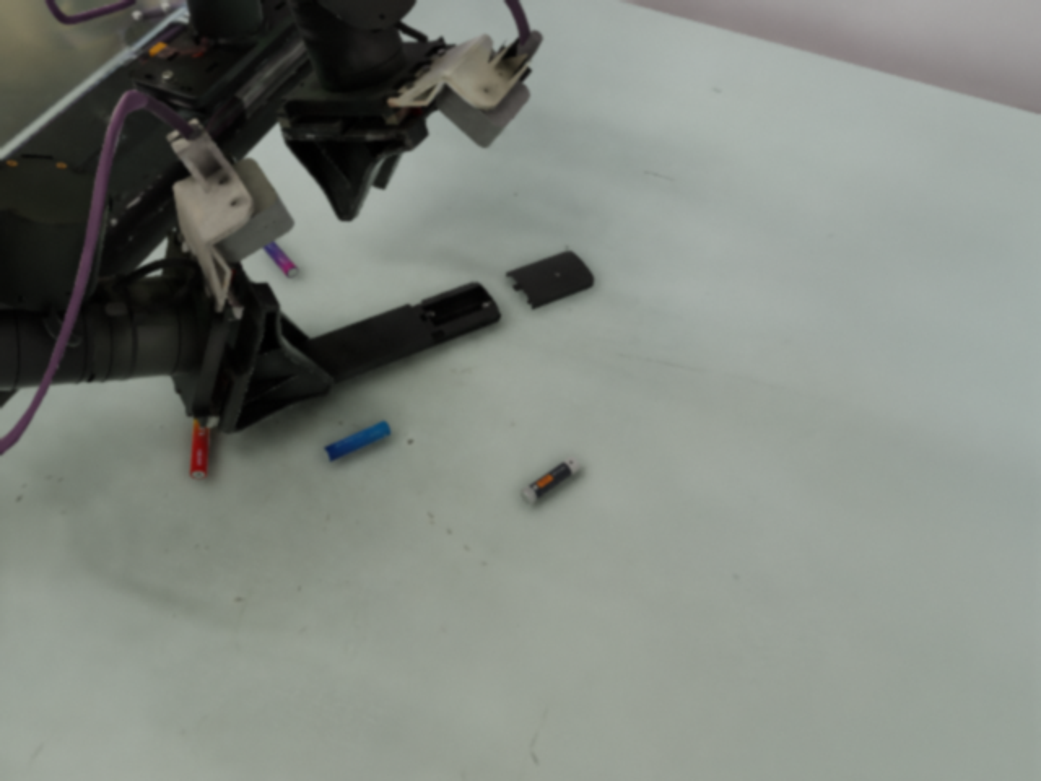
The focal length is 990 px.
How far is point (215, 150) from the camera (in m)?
0.51
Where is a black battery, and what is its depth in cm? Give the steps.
Position in the image: (555, 480)
Edges: (522, 499), (577, 461)
Span in the image = √((577 - 522)² + (499 - 461)²) = 67 px
Actual span ≈ 4.4 cm
Distance from the camera = focal length × actual span / span in the image = 990 × 4.4 / 67 = 65.0 cm
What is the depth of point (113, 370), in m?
0.54
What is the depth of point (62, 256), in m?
0.47
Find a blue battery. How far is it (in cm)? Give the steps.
Position in the image: (332, 451)
Edges: (325, 455), (390, 426)
Span in the image = √((390 - 325)² + (455 - 426)²) = 71 px
Actual span ≈ 4.5 cm
Distance from the camera = focal length × actual span / span in the image = 990 × 4.5 / 71 = 62.7 cm
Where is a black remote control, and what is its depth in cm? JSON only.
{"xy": [342, 357], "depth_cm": 66.1}
